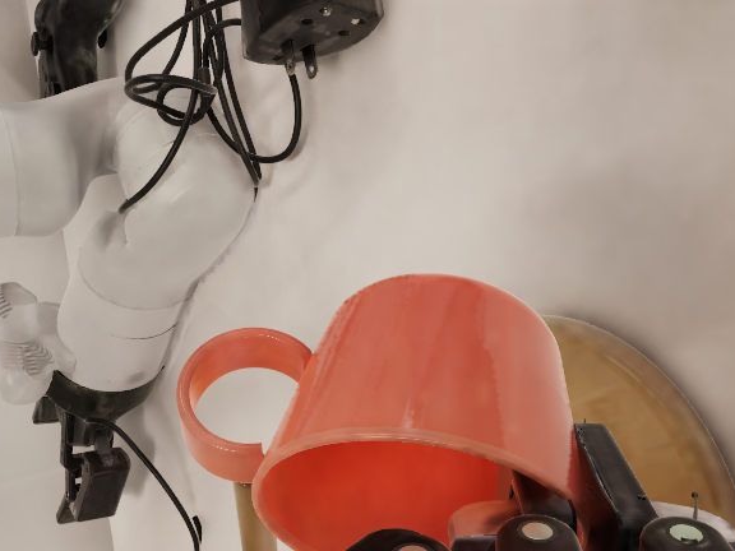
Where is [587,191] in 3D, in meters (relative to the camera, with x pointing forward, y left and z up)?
(0.319, -0.079, 0.030)

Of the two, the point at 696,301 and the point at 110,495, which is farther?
the point at 110,495

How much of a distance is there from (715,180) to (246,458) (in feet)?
0.622

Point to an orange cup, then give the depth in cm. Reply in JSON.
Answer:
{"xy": [425, 435], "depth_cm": 13.2}

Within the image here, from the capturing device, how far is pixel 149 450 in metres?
0.653

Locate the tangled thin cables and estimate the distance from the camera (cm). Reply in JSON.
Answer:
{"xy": [160, 78], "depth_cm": 40.5}

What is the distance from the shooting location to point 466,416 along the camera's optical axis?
135 millimetres

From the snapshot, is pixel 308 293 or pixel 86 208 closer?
pixel 308 293

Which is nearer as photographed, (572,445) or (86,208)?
(572,445)

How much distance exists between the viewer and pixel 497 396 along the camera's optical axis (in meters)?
0.140

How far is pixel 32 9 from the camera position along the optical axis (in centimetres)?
85.9

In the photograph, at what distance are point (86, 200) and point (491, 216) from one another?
486mm

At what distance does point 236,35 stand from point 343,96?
12.2 centimetres

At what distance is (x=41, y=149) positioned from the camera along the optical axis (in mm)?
449

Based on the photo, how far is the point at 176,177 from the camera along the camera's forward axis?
0.475m

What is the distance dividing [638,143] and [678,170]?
0.73 inches

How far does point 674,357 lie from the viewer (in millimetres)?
292

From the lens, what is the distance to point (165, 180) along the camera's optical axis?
0.476 m

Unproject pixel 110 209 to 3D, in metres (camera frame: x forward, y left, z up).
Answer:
(0.560, 0.161, 0.041)
